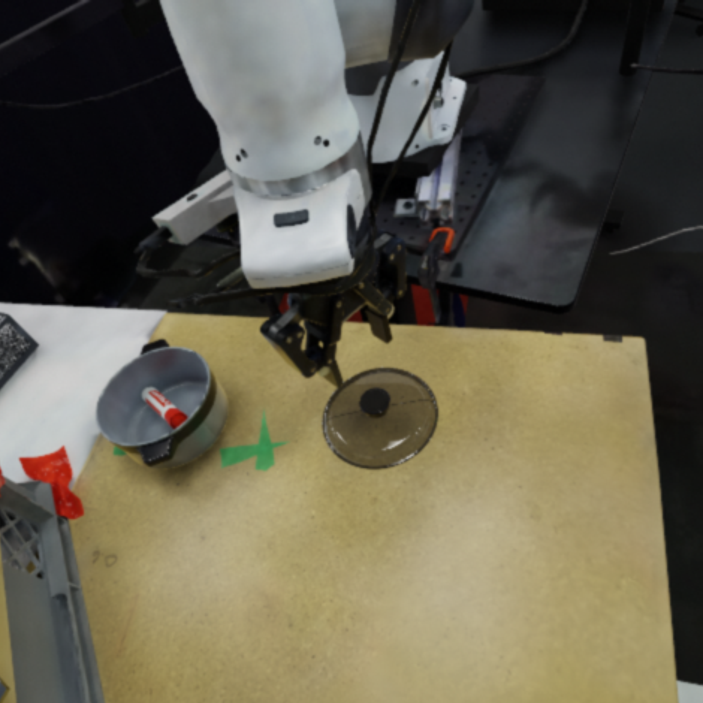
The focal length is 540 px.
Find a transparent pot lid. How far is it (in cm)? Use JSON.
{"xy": [394, 398], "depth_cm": 56.0}
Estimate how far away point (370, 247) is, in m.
0.381
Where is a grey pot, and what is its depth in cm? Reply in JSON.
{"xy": [180, 443], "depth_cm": 54.7}
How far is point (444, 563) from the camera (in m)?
0.470
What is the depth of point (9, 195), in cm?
149.7
